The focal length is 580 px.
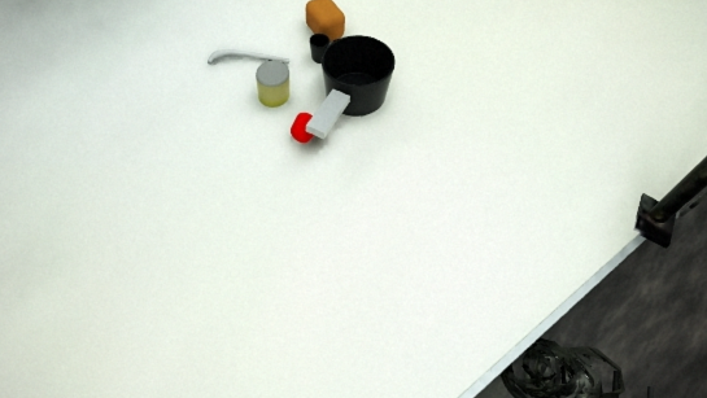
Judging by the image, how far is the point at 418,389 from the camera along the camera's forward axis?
0.622 metres

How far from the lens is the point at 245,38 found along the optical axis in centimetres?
87.7

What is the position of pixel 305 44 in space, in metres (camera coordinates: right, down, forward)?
(-0.073, -0.235, 0.876)

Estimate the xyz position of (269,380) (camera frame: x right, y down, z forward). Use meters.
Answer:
(-0.089, 0.193, 0.619)

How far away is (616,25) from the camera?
937mm

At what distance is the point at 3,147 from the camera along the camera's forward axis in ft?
2.471

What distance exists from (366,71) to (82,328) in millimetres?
499

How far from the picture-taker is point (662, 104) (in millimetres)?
852

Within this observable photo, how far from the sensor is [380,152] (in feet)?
2.559

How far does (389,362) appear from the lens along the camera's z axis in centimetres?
63.5

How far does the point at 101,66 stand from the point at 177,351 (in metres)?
0.443

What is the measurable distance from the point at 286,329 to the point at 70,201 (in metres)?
0.316

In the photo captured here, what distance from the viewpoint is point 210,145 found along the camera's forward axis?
771 mm

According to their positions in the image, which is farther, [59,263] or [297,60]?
[297,60]

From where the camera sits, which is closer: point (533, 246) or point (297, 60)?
point (533, 246)

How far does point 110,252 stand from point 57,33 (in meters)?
0.388

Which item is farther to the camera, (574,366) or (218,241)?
(574,366)
